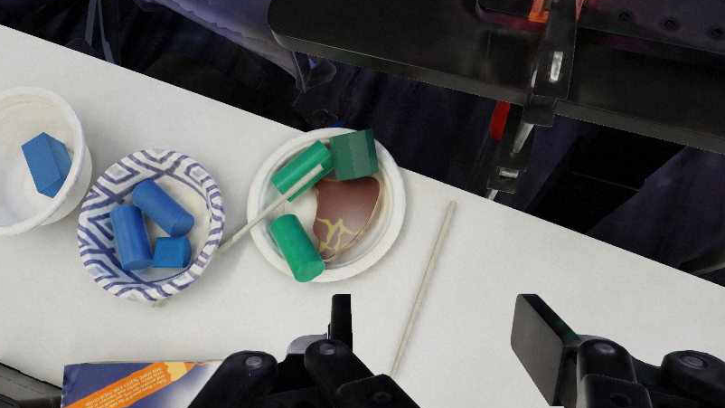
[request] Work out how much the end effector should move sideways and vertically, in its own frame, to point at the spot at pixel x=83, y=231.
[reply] left 11.2 inches, then down 1.9 inches
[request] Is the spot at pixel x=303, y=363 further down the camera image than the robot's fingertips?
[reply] yes
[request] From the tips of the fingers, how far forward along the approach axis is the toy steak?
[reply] 10.4 inches
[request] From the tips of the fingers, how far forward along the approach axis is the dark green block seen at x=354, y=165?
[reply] 10.5 inches
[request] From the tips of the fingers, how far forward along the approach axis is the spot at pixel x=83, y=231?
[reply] 11.0 inches
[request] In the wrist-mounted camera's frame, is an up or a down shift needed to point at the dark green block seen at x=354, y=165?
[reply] up
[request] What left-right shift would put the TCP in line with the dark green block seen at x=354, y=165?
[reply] left 0.8 inches
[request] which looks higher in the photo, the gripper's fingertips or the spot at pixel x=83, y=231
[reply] the spot at pixel x=83, y=231
